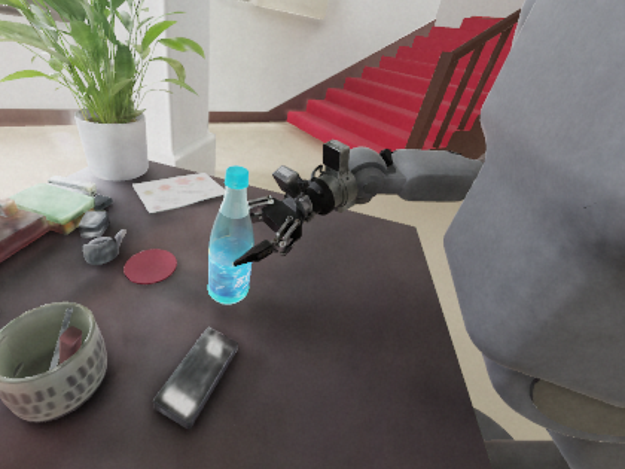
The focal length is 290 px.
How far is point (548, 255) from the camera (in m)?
0.21
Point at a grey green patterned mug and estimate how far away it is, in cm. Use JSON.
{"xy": [12, 358], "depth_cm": 33.5}
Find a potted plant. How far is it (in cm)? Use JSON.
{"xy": [101, 121], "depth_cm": 74.1}
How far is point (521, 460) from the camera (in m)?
0.51
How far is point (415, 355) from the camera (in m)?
0.47
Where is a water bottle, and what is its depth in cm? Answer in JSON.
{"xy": [222, 247], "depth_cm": 39.9}
